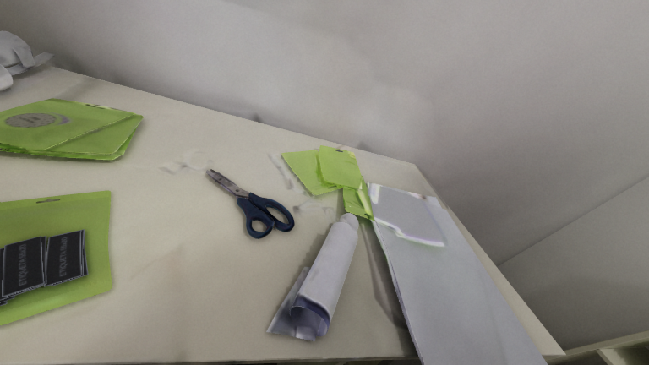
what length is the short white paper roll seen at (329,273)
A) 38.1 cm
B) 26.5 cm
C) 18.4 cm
C

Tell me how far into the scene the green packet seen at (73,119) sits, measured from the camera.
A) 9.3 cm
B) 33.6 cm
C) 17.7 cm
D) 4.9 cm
B

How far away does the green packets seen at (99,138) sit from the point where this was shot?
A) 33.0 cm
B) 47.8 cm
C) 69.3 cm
A

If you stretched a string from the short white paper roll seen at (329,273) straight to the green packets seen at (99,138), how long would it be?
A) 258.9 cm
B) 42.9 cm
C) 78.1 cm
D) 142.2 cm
B

